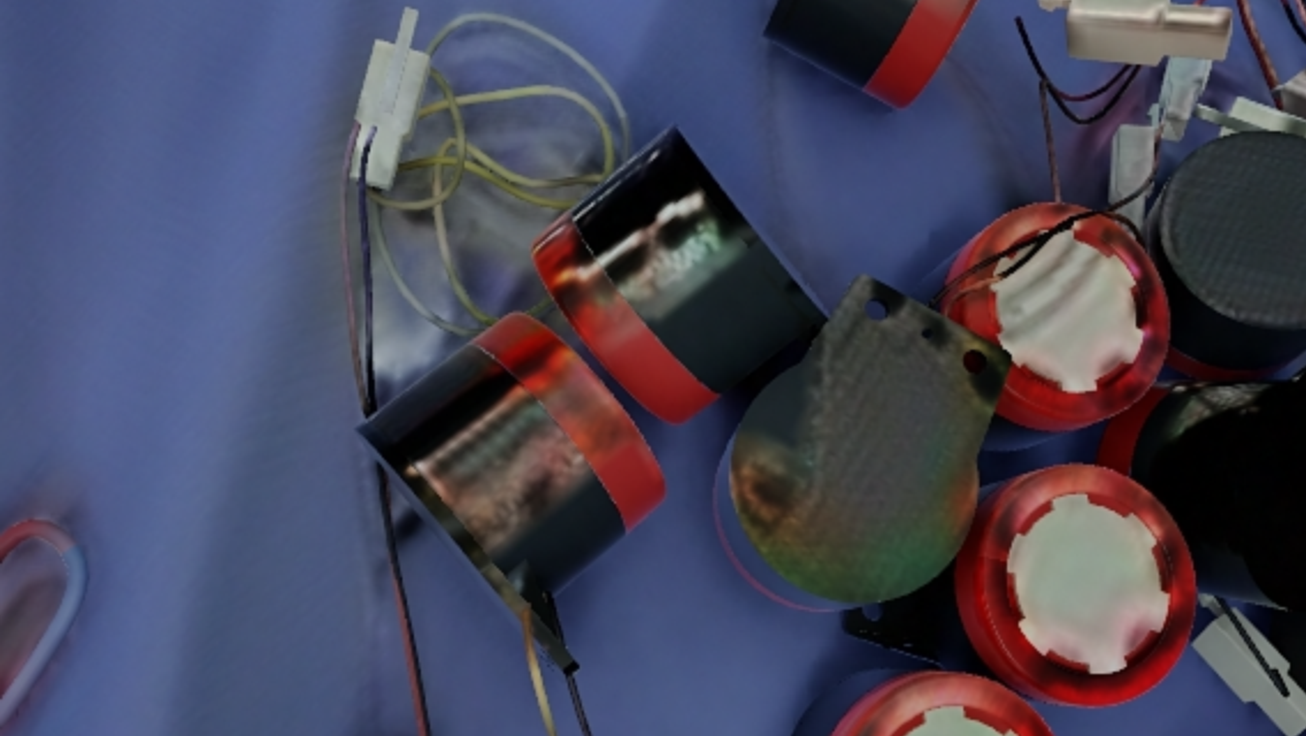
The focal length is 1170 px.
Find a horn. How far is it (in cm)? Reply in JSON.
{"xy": [497, 502], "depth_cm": 22.0}
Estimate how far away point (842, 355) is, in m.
0.25
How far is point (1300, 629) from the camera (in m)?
0.29
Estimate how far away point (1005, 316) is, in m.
0.27
